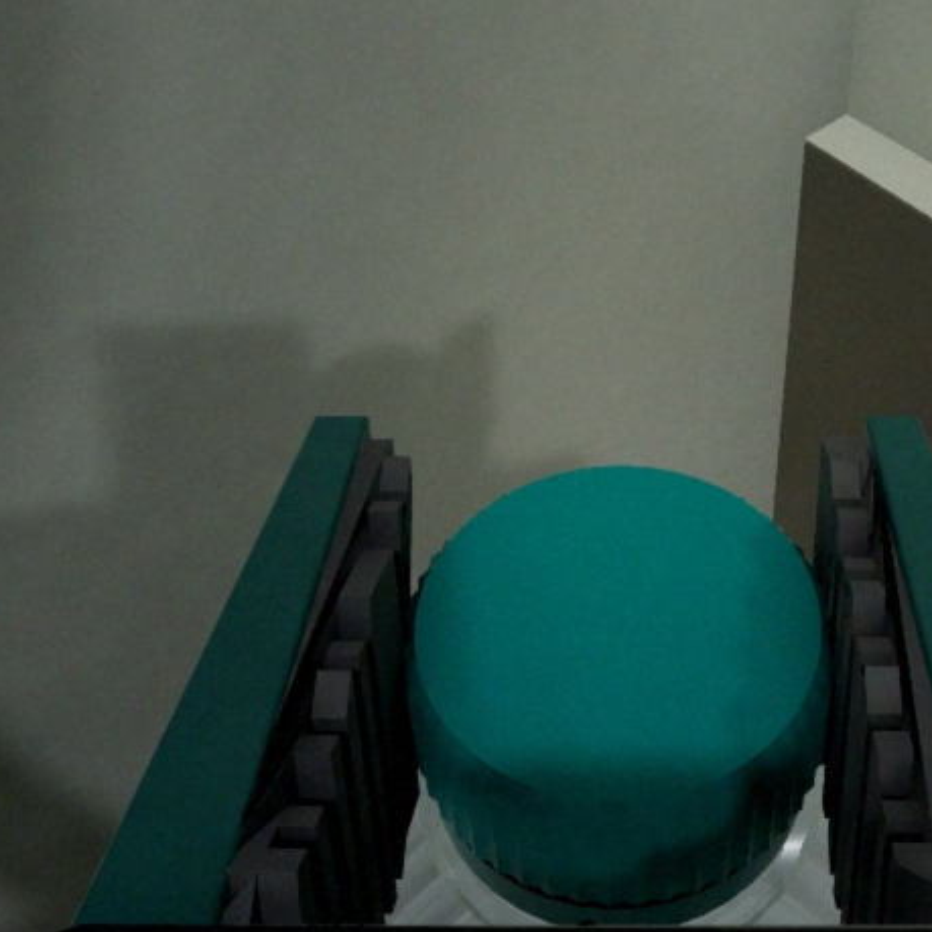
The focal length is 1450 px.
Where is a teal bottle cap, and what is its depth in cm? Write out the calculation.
Position in the image: (604, 754)
Opposite edges: (619, 464), (619, 901)
Size in pixels = 901 - 464 = 437 px
Physical size: about 3.2 cm
Depth = focal length * physical size / size in pixels = 1450 * 3.2 / 437 = 10.6 cm
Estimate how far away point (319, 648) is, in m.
0.087
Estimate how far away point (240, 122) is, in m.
0.215
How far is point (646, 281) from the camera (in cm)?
30.9
